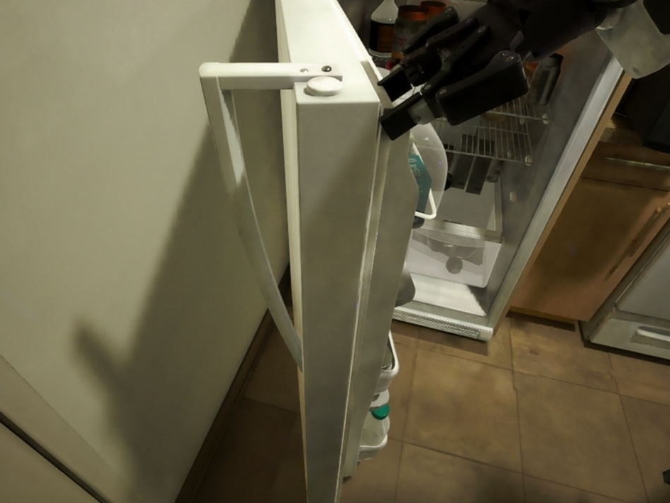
**Let me know the depth of the fridge door at x=343, y=140.
(1) 0.32 meters (2) 0.49 meters (3) 0.21 meters**
(1)

**How distant is the fridge door at x=343, y=140 from the crisper drawer at x=466, y=254?
(1) 0.36 meters (2) 0.68 meters (3) 1.26 meters**
(3)

**farther from camera: the surface at x=159, y=403 than the crisper drawer at x=466, y=254?
(1) Yes (2) No**
(2)

**how far away is the surface at x=416, y=381 from the surface at x=288, y=408
(1) 0.45 meters (2) 1.08 meters (3) 1.67 meters (4) 0.69 meters**
(1)

